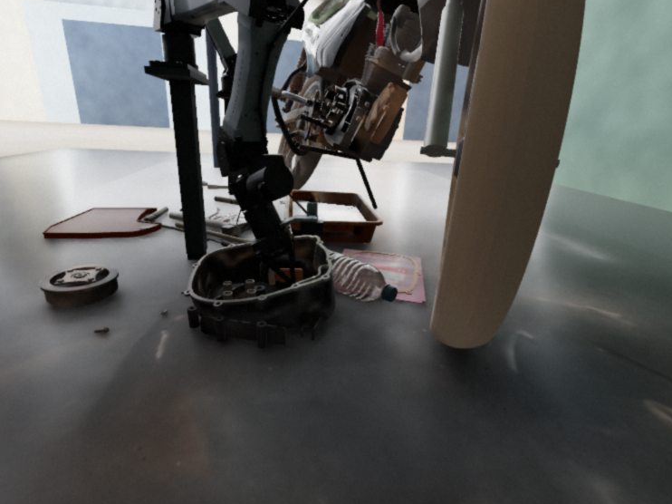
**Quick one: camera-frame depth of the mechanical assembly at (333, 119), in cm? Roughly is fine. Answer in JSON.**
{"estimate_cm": 110}

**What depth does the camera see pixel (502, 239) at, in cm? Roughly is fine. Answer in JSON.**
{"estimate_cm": 31}

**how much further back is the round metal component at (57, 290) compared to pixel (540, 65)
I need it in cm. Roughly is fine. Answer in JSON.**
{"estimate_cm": 34}

